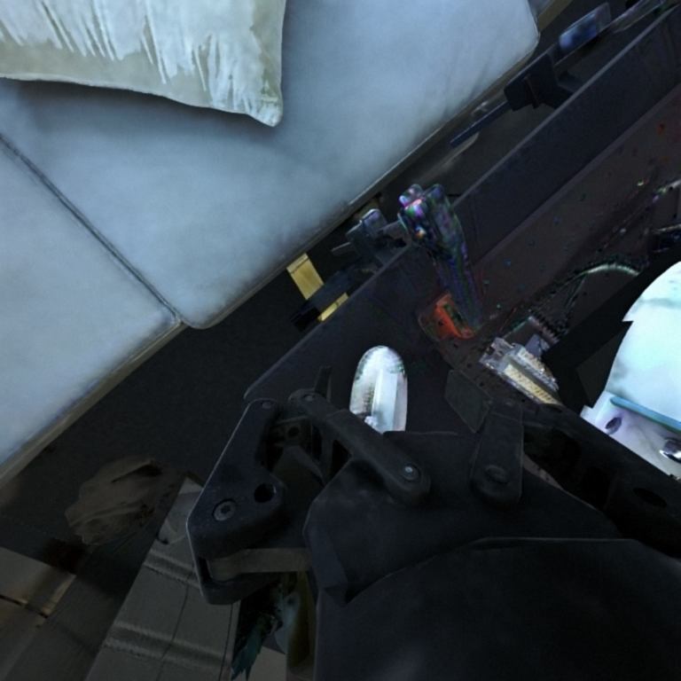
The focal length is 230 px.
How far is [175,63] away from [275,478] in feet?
1.516

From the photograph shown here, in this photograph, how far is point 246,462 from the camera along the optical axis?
0.239ft

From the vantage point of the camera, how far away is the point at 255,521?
0.189 feet

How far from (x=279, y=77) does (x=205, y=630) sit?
133.0 centimetres

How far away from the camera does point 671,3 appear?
0.161 metres

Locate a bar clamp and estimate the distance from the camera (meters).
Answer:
(540,86), 0.237 meters

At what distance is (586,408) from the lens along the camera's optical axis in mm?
183

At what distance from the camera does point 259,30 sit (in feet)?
0.902

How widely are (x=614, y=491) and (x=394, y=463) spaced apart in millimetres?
65

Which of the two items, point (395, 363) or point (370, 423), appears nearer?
point (370, 423)

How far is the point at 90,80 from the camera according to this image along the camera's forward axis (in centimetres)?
29.7

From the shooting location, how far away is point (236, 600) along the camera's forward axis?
62 millimetres

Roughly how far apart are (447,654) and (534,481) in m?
0.066

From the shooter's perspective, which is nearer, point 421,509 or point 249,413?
point 421,509

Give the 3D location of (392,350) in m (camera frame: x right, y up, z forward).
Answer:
(0.037, -0.007, 0.168)

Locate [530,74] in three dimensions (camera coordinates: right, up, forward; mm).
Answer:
(191, 267, 235)

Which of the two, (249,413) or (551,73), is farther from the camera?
(551,73)

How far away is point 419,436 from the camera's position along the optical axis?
0.297 feet
